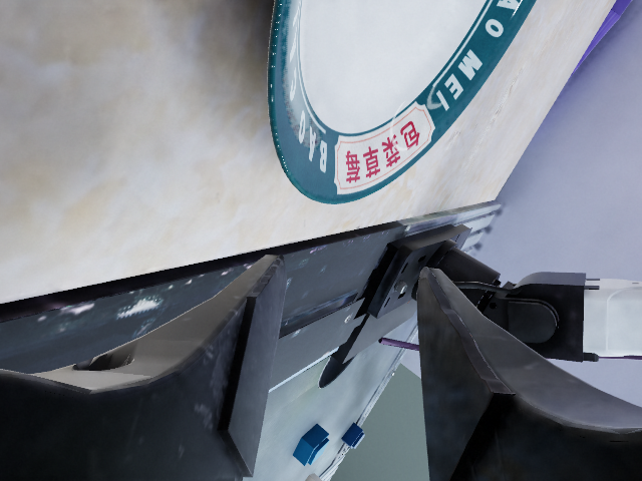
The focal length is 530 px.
What depth does the camera see the blue block at <307, 453> at in centimeters? 59.2 cm
Which sits in front relative to the camera, the point at <235, 146> or the point at <292, 72>? the point at <292, 72>
If I'm looking through this camera, how far away is the point at <79, 178> in centimeters? 15.1 cm
What is the direct line distance between the blue block at <307, 453> and the point at <235, 146> in centimeters? 48.1 cm
i need the depth for the point at <469, 135>
I need it in centimeters. 44.4 cm
